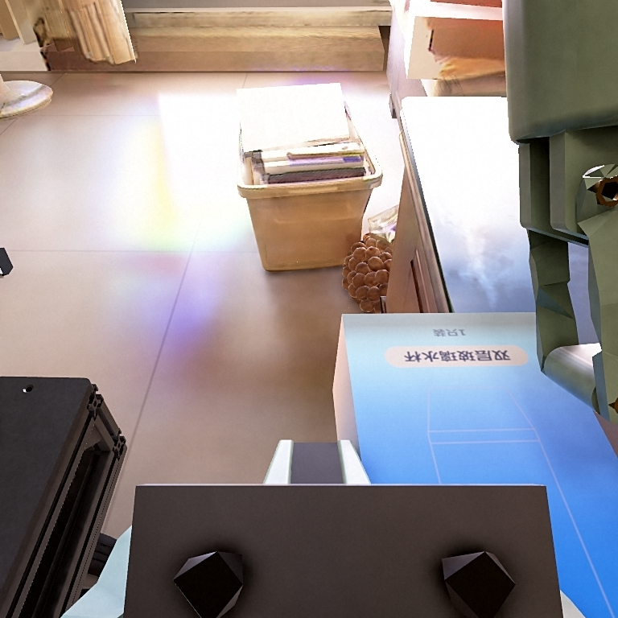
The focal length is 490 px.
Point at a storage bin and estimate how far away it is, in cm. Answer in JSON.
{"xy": [310, 130], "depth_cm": 108.7}
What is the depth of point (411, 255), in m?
0.588
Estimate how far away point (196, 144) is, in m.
1.632
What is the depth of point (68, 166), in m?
1.539
